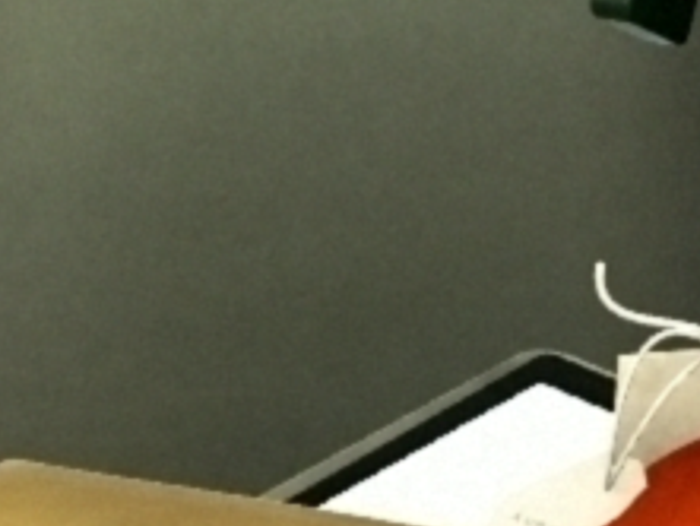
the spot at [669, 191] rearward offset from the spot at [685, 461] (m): 1.4
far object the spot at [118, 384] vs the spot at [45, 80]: spot at [45, 80]
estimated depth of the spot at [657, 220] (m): 2.3
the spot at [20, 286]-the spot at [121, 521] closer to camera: spot at [121, 521]
